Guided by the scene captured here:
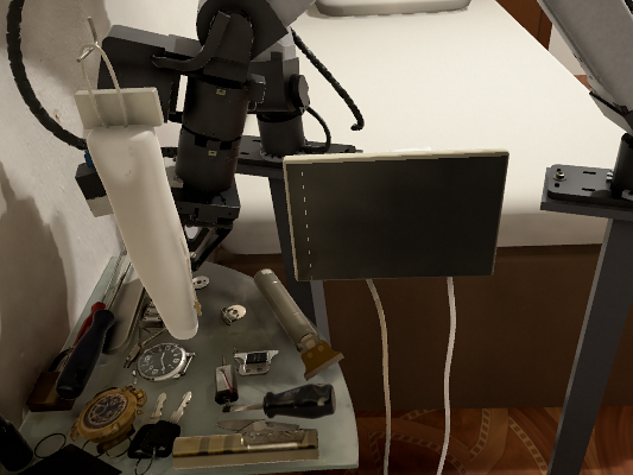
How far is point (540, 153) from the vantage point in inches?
45.35

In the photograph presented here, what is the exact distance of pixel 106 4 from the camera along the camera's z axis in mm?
682

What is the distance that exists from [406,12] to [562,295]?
149.7cm

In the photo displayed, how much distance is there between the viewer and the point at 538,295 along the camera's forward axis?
43.73 inches

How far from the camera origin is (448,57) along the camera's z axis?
172.7 cm

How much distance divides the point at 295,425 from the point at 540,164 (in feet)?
2.831

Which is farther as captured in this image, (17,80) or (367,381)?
(367,381)

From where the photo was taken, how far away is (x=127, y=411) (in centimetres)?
46.4

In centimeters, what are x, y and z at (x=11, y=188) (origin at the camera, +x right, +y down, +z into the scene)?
(-25.9, -4.2, 48.5)

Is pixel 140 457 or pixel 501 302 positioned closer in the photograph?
pixel 140 457

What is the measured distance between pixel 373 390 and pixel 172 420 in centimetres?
87.9

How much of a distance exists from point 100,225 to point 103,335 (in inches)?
6.48

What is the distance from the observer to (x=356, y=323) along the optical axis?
1173mm

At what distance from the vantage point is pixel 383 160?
27.6 cm

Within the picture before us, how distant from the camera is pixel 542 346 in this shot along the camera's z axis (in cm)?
118.8

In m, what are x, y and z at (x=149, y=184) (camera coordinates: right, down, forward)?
(-0.085, -0.027, 0.290)

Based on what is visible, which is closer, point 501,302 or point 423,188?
point 423,188
